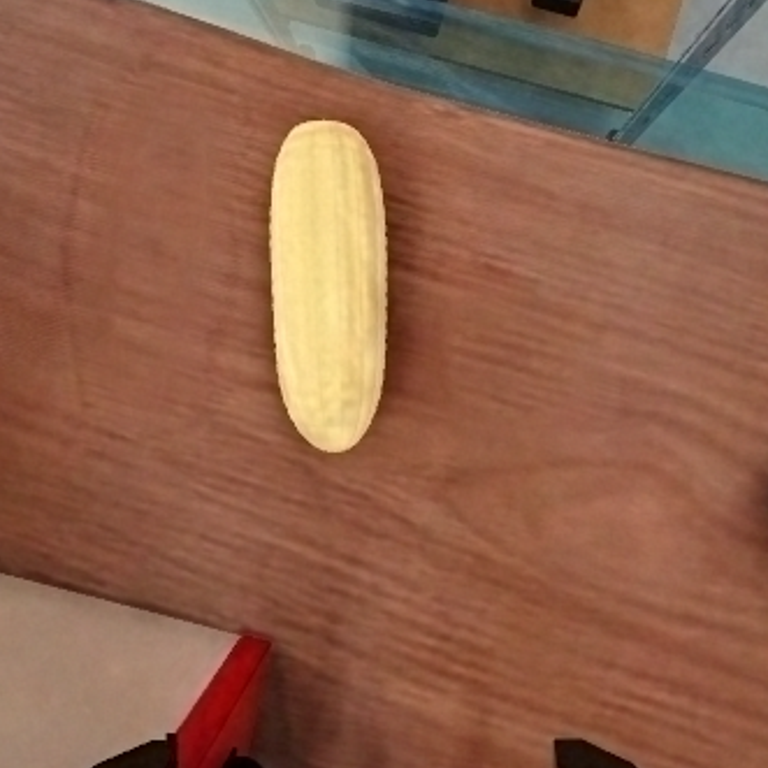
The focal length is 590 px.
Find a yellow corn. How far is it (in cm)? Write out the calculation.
Position in the image: (335, 305)
Endpoints: (328, 121), (328, 451)
Span in pixels = 451 − 121 = 330 px
True span ≈ 9.0 cm
Depth = focal length × true span ÷ span in pixels = 590 × 9.0 ÷ 330 = 16.1 cm
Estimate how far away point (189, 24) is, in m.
0.19
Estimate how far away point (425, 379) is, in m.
0.18
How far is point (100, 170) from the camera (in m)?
0.19
